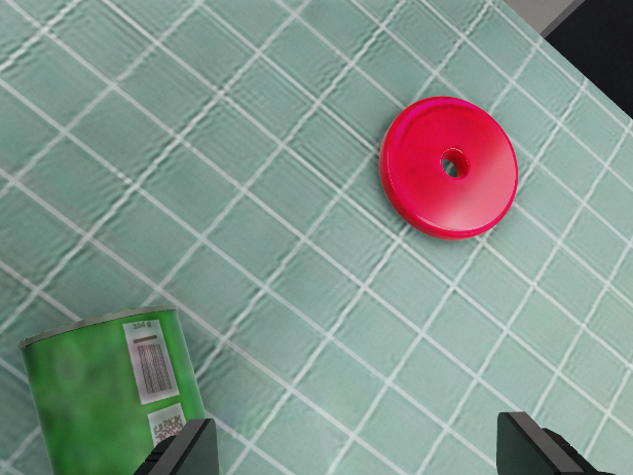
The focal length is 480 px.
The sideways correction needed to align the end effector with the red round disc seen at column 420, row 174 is 5 centimetres to the right.
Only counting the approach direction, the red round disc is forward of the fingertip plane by 17 centimetres.
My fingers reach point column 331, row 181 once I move 1 centimetre to the left, 9 centimetres up and 17 centimetres forward.
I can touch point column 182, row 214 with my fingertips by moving 10 centimetres to the left, 7 centimetres up and 14 centimetres forward.
